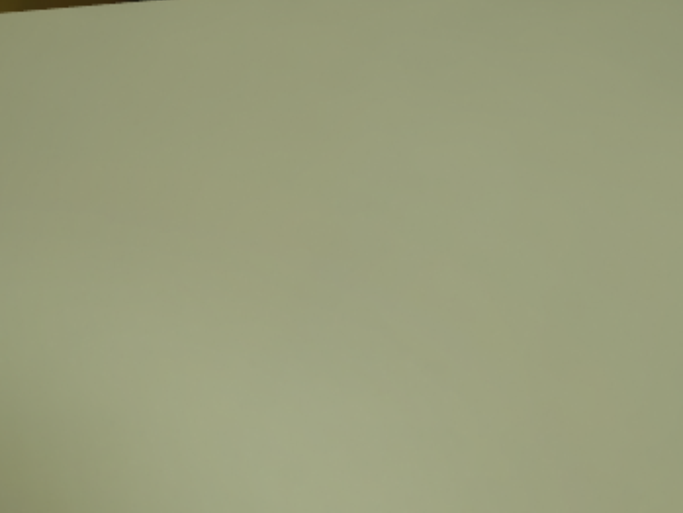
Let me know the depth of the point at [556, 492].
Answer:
about 20.8 inches
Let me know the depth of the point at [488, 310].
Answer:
about 22.4 inches
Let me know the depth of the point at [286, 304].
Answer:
about 22.5 inches
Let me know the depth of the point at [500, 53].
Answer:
about 25.0 inches
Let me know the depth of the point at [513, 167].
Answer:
about 23.8 inches
